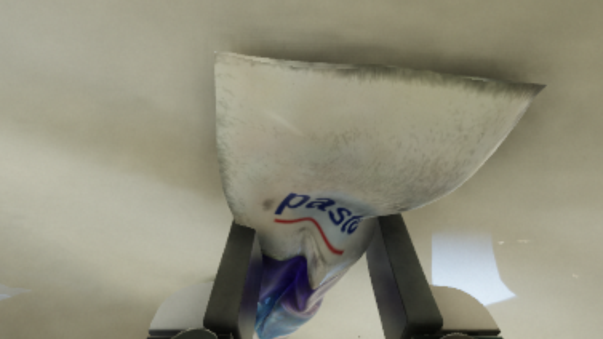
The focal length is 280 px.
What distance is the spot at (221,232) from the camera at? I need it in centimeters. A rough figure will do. 12 cm
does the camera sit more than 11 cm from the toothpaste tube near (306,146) No
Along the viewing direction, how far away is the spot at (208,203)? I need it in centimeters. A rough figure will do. 10 cm
